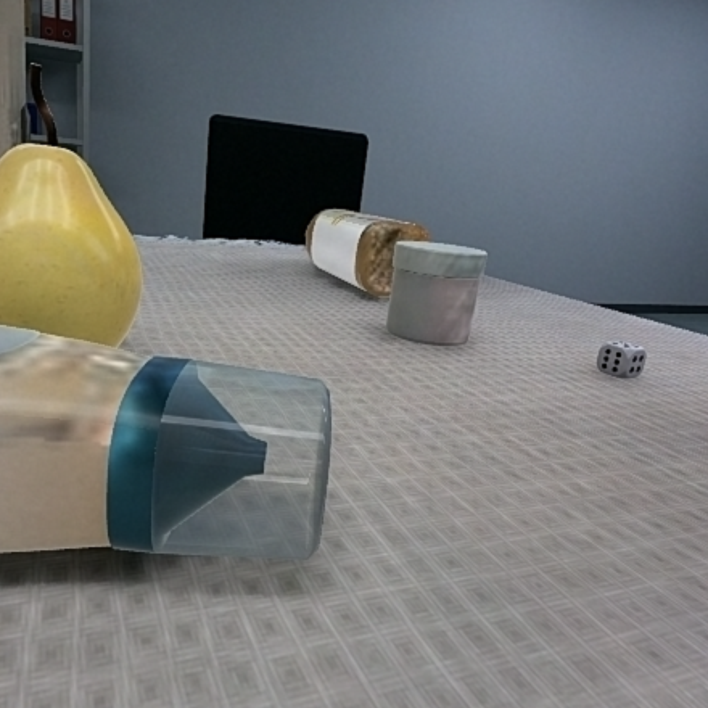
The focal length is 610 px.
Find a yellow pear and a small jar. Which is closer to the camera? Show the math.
Yellow pear: pixel (29, 248), depth ~ 20.3 cm
Small jar: pixel (414, 316), depth ~ 33.8 cm
Depths: 20.3 < 33.8
Answer: yellow pear
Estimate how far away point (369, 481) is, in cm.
17.6
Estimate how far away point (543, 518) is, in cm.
16.5
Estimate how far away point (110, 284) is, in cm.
22.0
